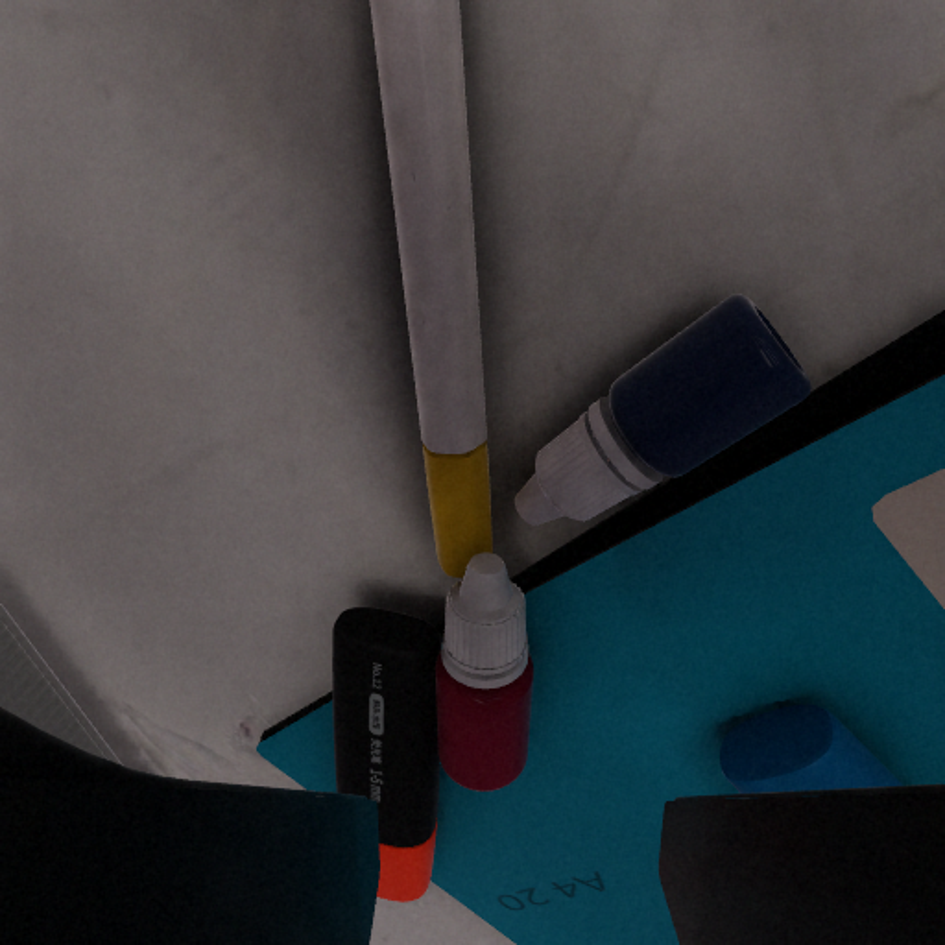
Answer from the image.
Q: As the gripper's camera sees it, which way, up or down, to aim at the white pen at (x=425, y=106)?
A: up
Q: What left-right shift would put the TCP in line with the dark red bottle at (x=469, y=720)? I need it in cm.
A: 0.7 to the left
Q: In the direction the gripper is pointing, how far off is the small dark blue bottle at (x=717, y=401)? I need it in cm. Digits only.
A: 3.5
